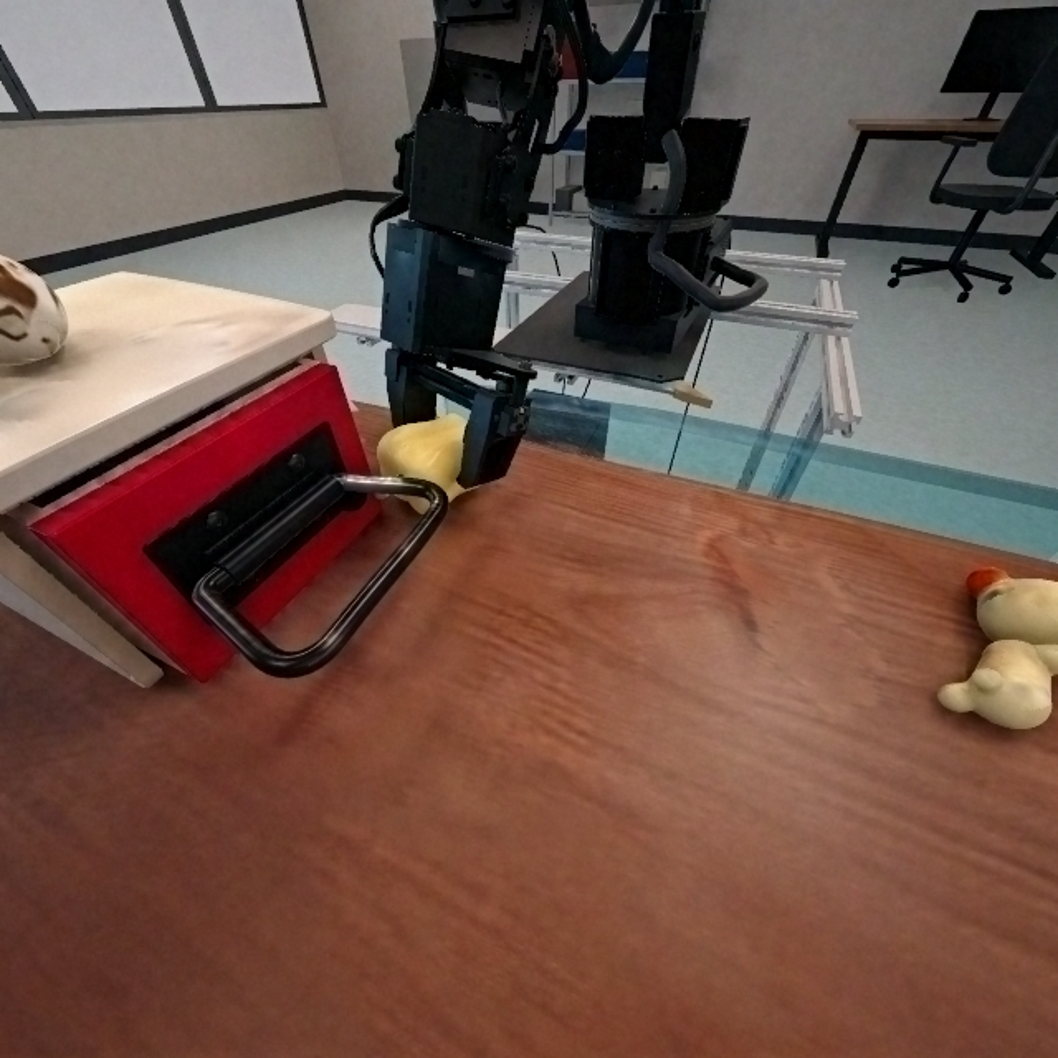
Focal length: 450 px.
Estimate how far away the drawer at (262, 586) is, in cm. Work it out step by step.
Physical size: about 9.6 cm
Endpoints: (181, 431), (308, 674)
Size in pixels = sqrt((308 - 181)^2 + (674 - 431)^2) = 274 px
Distance = focal length * physical size / size in pixels = 450 * 9.6 / 274 = 15.8 cm
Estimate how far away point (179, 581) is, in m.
0.158
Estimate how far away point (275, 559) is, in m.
0.193
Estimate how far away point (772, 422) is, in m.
0.756
